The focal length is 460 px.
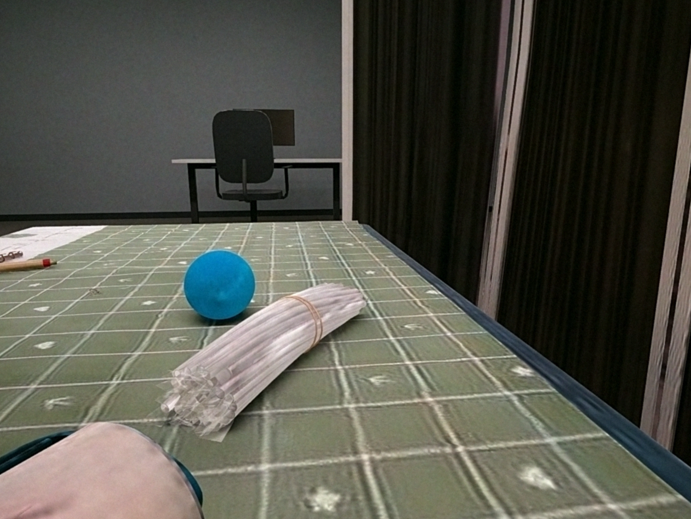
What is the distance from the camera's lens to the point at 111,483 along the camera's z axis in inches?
3.37

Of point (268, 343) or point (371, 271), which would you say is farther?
point (371, 271)

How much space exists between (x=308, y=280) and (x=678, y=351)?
489mm

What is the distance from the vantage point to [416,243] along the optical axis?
1137mm

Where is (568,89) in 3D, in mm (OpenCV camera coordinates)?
(398, -302, 825)

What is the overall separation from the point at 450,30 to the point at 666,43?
0.504 meters

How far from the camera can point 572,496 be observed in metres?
0.205

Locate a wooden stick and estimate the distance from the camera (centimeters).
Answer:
(7, 265), 59.5 centimeters

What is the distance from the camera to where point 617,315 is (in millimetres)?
717

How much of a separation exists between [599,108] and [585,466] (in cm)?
67.9

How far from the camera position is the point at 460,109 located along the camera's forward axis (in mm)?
1037

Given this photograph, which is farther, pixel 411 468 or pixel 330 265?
pixel 330 265

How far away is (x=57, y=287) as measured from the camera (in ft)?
1.721

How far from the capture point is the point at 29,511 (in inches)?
3.01

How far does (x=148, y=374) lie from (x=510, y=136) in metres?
0.935

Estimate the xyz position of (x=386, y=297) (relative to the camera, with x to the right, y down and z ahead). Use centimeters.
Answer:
(4.3, 4.0, 49.1)

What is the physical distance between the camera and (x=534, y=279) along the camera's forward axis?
3.094 ft

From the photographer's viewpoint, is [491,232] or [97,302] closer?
[97,302]
